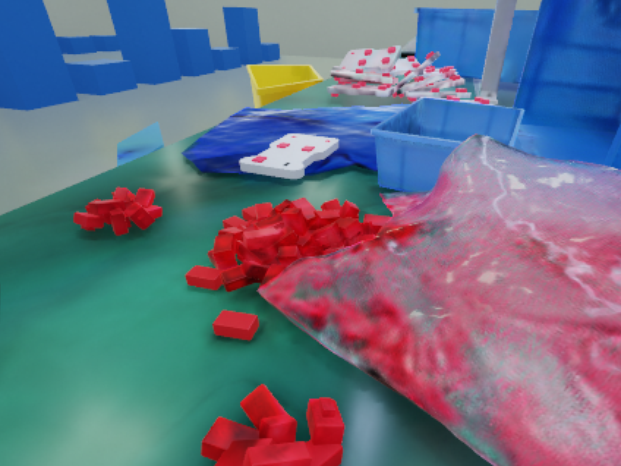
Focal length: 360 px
Now find how far the spot at pixel x=570, y=200 is from the red rectangular block at x=230, y=318.
[1] 3.2 inches
[2] 4.9 inches
[3] 7.5 inches
[4] 2.1 inches
3
how far is it the spot at pixel x=592, y=198 to the spot at pixel x=460, y=419
[1] 11.1 inches
[2] 5.2 inches
[3] 23.9 inches
[4] 2.4 inches
2
farther from camera: the spot at pixel x=460, y=419 or the spot at pixel x=570, y=200?
[1] the spot at pixel x=460, y=419
[2] the spot at pixel x=570, y=200
2
